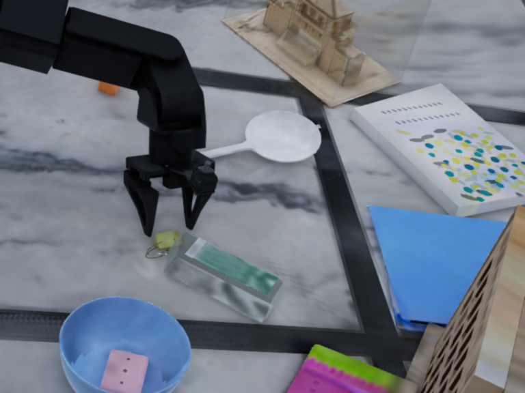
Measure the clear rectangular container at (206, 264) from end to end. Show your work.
Physical size ≈ 15.1 cm
Endpoints: (169, 249), (275, 303)
Size in pixels = √((275 − 169)² + (303 − 249)²) = 119 px
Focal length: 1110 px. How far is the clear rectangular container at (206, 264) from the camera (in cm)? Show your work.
Distance from the camera = focal length × physical size ÷ size in pixels = 1110 × 15.1 ÷ 119 = 140.8 cm
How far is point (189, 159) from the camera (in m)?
1.441
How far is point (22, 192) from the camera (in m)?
1.502
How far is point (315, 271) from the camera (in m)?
1.528
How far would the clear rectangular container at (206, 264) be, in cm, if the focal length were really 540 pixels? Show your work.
Distance from the camera = focal length × physical size ÷ size in pixels = 540 × 15.1 ÷ 119 = 68.5 cm
